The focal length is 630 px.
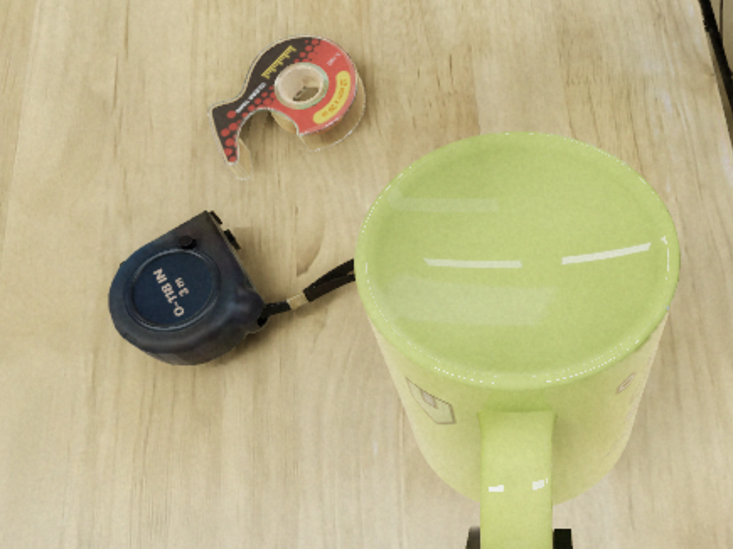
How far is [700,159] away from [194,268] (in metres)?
0.263

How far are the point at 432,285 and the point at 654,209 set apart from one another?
6.2 centimetres

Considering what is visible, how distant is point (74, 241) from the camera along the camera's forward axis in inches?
15.23

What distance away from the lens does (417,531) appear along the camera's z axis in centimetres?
29.0

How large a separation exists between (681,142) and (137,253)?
28.1 centimetres

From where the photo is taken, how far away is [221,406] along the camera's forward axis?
33.5 centimetres

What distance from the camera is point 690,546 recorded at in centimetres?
25.5

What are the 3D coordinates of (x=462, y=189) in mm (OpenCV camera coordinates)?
(28, -23, 178)

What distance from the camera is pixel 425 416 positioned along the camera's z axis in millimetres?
176

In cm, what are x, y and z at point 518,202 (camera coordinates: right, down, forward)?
(4.3, -1.9, 17.1)

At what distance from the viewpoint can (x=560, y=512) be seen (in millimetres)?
275

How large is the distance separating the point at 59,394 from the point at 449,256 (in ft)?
0.858

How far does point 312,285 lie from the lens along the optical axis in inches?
13.04

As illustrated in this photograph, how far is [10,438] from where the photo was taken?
35.5 centimetres
